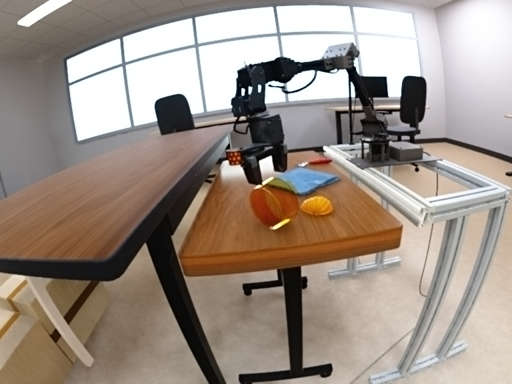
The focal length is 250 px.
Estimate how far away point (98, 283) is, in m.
1.09
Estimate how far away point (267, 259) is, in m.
0.39
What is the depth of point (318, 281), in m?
1.20
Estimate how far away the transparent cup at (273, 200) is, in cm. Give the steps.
Real size ~ 7.9 cm
Edge pixels: (264, 182), (286, 222)
Apparent size = sqrt((286 - 264)**2 + (222 - 182)**2) = 46 px
Distance from the camera = focal length * real size / apparent size = 250 * 7.9 / 46 = 42.9 cm
